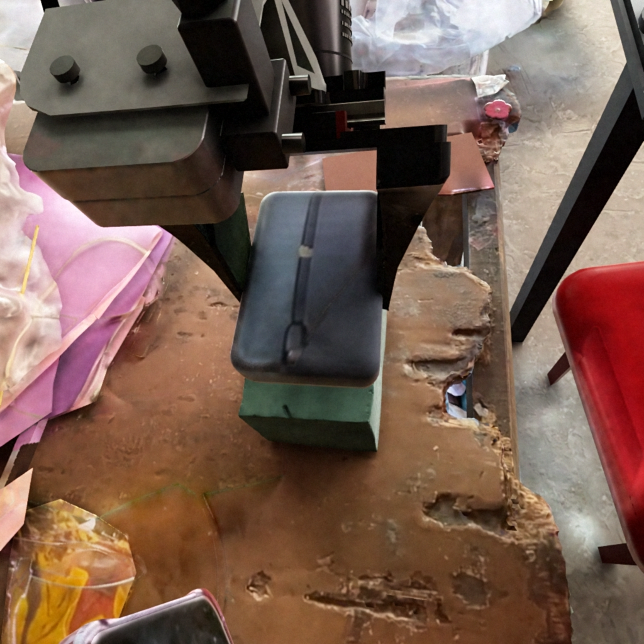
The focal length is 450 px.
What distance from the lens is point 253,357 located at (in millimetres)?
219

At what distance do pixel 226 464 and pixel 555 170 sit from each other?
128.4 cm

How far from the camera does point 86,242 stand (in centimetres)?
41.5

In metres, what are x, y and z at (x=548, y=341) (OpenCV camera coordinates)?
(0.531, 0.045, 1.068)

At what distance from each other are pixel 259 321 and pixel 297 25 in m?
0.14

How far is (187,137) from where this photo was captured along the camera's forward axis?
9.1 cm

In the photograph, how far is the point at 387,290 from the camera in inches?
8.95

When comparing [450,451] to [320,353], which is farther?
[450,451]

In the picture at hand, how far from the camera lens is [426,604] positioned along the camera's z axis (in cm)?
27.5

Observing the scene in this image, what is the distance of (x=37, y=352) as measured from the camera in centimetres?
35.6

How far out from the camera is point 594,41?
137.9cm

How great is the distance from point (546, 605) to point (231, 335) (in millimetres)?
280

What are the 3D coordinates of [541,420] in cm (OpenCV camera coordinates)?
(47.9, 21.5, 99.2)

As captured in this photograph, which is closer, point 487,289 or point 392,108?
point 487,289

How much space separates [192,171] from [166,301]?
0.33 metres

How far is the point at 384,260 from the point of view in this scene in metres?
0.21

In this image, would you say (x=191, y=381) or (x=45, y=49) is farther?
(x=191, y=381)
